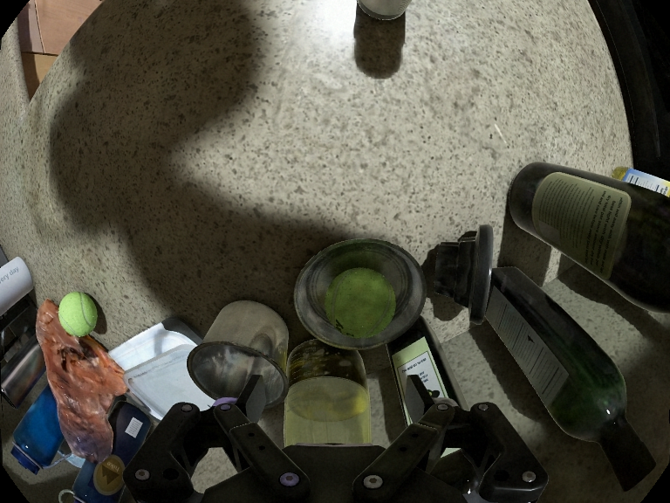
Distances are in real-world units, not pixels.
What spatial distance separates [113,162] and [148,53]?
0.125 m

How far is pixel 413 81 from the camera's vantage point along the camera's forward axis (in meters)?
0.206

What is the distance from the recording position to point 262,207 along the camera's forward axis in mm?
251

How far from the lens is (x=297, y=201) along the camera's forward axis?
0.250 meters

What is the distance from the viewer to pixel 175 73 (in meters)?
0.193

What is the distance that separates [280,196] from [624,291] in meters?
0.297

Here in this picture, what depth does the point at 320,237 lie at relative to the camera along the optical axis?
265 millimetres

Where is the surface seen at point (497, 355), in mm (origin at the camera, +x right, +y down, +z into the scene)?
(189, 121, 262)

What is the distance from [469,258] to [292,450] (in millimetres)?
201

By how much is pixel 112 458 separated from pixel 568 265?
2.700 ft

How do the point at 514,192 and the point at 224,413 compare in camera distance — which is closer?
the point at 224,413

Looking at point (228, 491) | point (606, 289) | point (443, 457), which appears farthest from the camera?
point (606, 289)

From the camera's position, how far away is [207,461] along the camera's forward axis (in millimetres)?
306

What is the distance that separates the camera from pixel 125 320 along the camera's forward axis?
12.11 inches

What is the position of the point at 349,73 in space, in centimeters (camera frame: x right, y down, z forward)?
(1.3, -15.5, 20.4)

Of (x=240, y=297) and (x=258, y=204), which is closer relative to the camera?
(x=258, y=204)

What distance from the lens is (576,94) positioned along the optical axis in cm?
19.6
